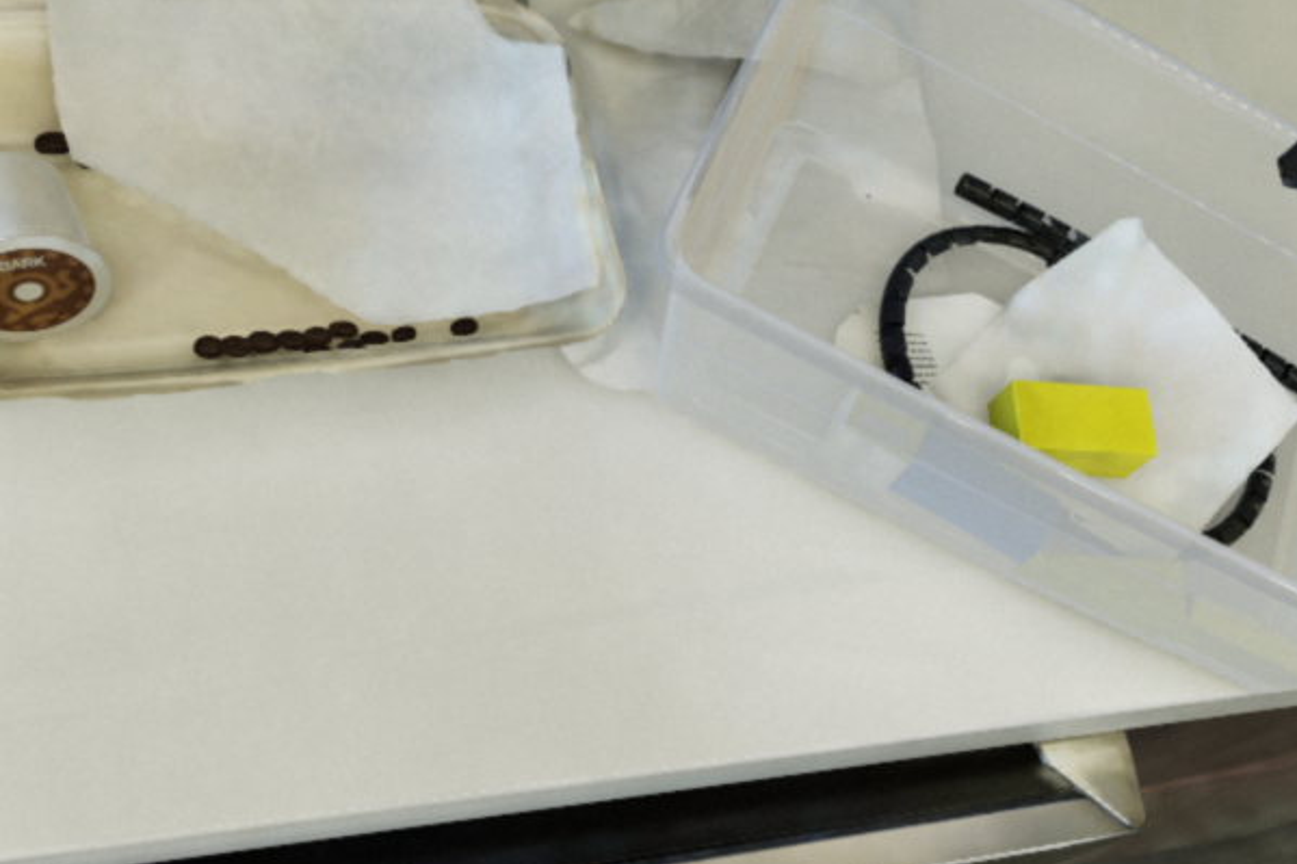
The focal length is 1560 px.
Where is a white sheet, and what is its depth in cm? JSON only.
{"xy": [397, 195], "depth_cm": 56.6}
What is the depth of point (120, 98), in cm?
53.4
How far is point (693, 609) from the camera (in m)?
0.571
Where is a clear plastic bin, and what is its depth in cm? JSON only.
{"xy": [934, 57], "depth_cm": 63.2}
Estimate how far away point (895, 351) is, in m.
0.635
